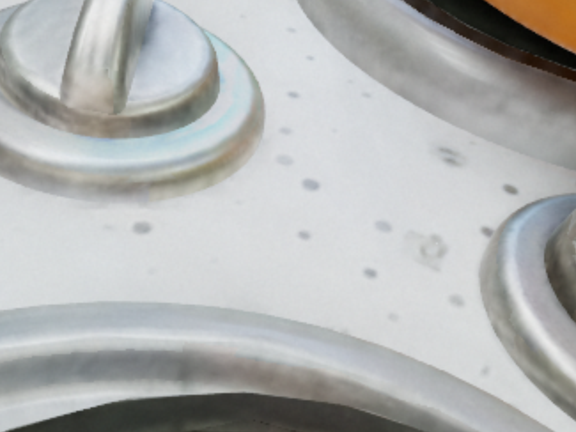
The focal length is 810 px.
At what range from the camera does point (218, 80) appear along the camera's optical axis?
0.448 feet

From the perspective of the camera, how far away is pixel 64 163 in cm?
11.6

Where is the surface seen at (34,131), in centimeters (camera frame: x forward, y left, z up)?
(11.9, 3.7, 1.2)

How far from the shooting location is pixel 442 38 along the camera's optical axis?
15.5cm

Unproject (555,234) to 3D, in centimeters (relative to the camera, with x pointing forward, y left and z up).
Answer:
(12.1, -4.0, -0.3)

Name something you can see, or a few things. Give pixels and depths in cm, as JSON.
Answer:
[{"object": "stove knob", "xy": [103, 66], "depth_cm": 11.8}]

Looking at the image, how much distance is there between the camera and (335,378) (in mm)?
87

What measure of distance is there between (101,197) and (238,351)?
1.65 inches

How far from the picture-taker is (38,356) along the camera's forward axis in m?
0.082

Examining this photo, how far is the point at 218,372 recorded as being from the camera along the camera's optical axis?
0.286 feet

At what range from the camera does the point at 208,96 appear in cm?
13.1

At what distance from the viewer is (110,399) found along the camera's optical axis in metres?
0.085
